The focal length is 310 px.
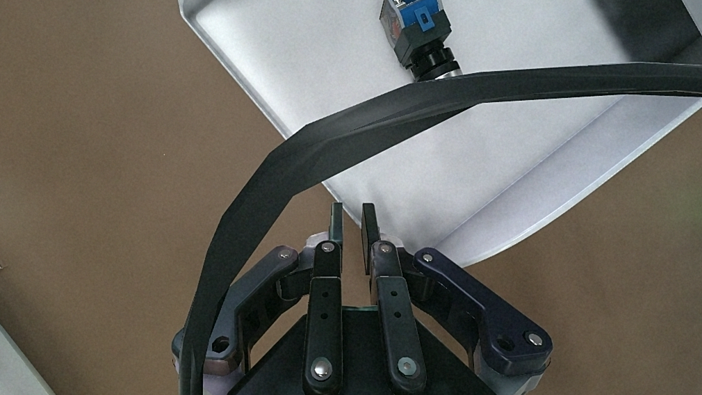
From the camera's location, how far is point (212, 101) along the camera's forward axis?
0.35 meters

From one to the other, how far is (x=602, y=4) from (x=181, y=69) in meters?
0.40

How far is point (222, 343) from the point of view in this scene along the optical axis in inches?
4.21

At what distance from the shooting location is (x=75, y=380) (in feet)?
1.32

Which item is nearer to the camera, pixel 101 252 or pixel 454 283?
pixel 454 283

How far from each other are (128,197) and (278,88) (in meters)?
0.27

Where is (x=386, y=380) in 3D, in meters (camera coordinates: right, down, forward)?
(0.010, 0.054, 0.096)

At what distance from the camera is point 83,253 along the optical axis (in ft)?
1.22

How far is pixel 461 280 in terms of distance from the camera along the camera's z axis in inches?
5.09

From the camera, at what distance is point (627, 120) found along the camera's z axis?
217mm

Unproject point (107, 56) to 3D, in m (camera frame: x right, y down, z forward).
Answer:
(-0.273, -0.158, 0.331)

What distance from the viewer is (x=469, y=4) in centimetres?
22.3

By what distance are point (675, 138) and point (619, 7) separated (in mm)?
321

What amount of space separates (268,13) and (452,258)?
0.22 metres

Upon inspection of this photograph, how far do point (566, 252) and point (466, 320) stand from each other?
1.335 ft

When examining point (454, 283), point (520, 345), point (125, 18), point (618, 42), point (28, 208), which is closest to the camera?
point (520, 345)

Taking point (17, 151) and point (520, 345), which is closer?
point (520, 345)

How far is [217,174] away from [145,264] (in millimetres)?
147

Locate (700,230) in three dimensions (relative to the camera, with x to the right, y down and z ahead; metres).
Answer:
(0.509, 0.047, 0.472)

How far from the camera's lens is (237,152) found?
369 mm

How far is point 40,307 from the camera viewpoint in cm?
37.9

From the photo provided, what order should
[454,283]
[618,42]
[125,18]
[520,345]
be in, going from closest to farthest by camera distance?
[520,345]
[454,283]
[618,42]
[125,18]

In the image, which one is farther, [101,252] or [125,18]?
[101,252]
